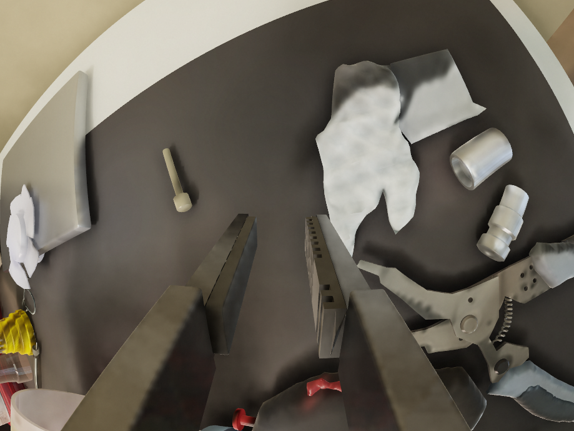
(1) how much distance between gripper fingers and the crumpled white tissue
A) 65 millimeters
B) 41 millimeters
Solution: A)
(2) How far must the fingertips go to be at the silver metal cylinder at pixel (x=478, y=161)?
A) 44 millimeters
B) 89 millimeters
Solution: B)
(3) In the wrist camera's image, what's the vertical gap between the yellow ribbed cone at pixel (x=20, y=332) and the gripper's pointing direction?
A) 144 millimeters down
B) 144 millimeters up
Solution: A)
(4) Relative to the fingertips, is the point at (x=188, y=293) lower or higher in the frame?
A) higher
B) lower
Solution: B)
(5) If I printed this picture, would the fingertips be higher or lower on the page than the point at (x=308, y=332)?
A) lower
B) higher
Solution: B)
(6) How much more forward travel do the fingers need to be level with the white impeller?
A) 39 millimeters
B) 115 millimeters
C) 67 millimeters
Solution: C)
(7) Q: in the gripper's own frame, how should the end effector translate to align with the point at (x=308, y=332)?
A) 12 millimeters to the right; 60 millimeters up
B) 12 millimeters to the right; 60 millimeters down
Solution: B)
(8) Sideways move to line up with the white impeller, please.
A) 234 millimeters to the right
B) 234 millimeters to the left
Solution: B)
